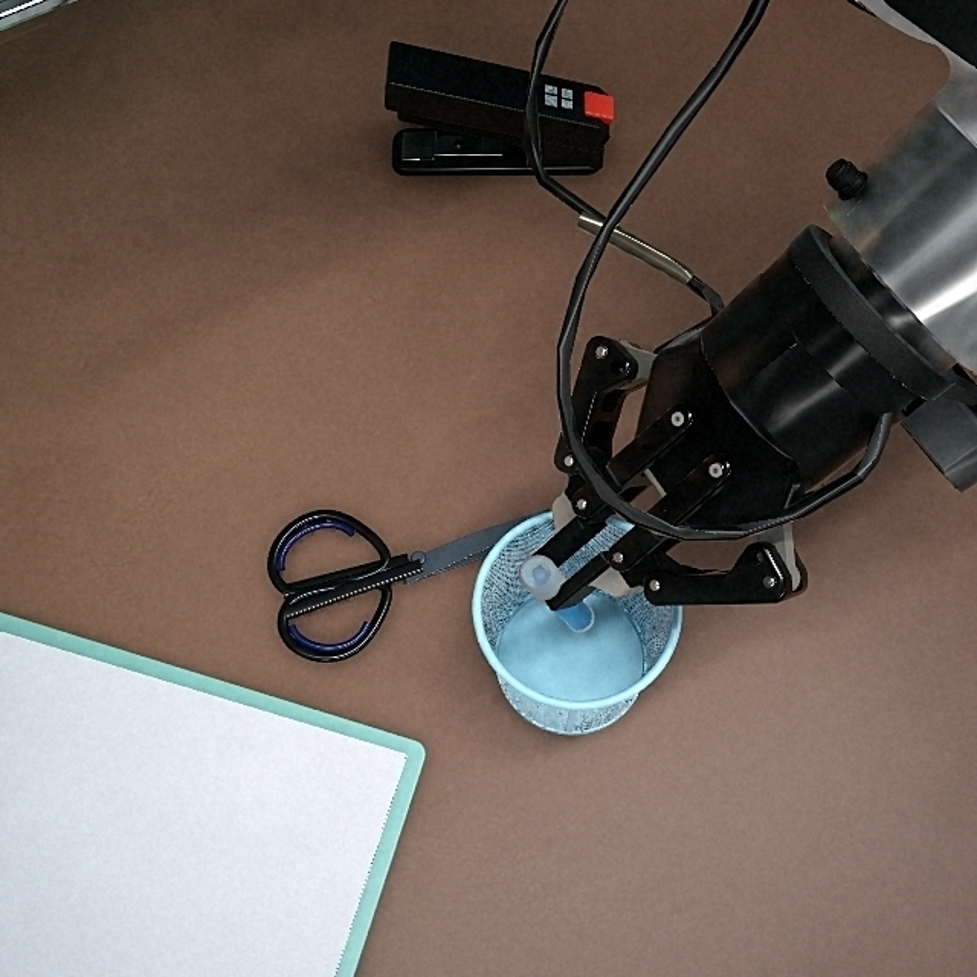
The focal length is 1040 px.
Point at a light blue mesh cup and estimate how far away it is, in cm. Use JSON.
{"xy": [565, 675], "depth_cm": 55.7}
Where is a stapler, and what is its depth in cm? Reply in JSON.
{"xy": [425, 90], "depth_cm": 63.1}
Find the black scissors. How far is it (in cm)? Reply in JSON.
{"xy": [432, 562], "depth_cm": 58.5}
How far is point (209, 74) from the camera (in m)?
0.748
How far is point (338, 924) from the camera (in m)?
0.509
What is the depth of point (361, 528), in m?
0.593
